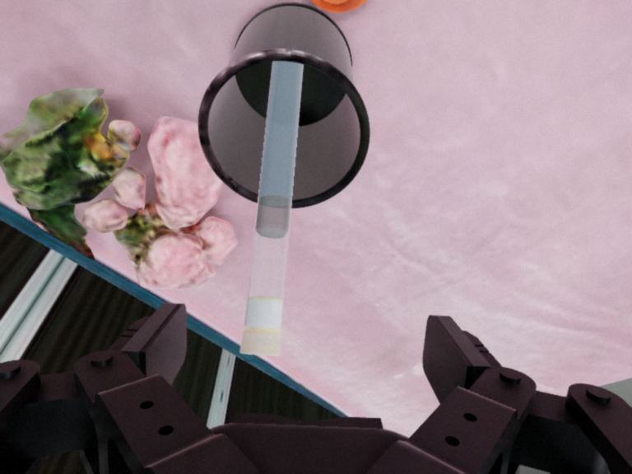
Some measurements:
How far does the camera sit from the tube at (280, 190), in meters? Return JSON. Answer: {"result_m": 0.228}
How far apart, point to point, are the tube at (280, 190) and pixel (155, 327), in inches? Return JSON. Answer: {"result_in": 4.7}
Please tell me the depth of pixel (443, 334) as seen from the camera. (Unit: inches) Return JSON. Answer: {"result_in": 5.2}
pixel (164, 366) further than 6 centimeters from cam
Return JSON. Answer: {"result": true}
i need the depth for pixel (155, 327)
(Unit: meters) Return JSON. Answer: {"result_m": 0.123}
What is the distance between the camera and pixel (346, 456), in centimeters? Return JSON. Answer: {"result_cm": 7.7}
